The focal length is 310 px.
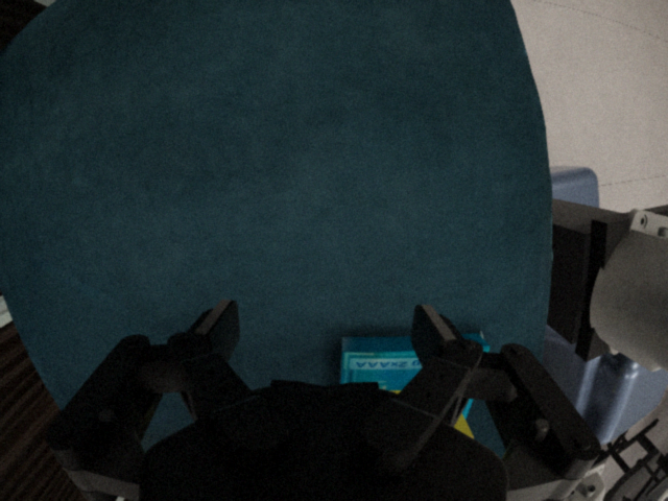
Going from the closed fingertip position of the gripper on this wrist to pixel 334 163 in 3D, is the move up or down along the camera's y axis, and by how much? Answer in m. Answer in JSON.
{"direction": "up", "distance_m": 0.101}

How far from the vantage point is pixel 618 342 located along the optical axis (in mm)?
227

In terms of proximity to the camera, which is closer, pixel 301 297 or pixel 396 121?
pixel 396 121

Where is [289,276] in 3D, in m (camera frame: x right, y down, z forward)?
(-0.038, 0.022, 0.260)

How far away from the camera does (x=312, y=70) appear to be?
0.22m

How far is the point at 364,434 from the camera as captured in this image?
5.3 centimetres

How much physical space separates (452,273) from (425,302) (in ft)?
0.12

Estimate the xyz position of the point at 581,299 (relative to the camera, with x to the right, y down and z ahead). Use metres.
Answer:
(0.287, 0.056, 0.273)

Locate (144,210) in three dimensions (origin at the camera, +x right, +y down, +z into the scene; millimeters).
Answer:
(-173, -37, 244)

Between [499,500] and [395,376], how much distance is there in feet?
0.74

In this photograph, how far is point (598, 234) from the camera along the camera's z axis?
241 mm

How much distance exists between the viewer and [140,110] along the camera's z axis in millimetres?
221

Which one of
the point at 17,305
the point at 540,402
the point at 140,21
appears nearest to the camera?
the point at 540,402

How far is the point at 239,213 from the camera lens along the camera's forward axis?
0.808ft

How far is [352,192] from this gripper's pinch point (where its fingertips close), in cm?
12.4

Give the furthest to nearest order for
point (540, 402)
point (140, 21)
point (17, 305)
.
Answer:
point (17, 305) > point (140, 21) > point (540, 402)

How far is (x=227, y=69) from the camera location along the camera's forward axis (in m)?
0.21

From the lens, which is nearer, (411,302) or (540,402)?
(540,402)

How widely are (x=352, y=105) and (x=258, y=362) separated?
0.813 feet

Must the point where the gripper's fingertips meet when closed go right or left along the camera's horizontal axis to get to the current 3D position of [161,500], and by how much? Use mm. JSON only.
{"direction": "left", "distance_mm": 29}

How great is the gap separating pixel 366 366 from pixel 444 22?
1.016 ft

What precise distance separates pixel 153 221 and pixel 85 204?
0.09m

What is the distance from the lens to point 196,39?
20.6 centimetres

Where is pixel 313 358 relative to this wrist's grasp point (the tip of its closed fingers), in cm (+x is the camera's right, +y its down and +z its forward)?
(-1.5, 7.0, 13.2)

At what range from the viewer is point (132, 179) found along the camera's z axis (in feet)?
0.78

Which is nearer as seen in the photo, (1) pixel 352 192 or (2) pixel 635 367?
(1) pixel 352 192

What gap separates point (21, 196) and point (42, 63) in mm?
164
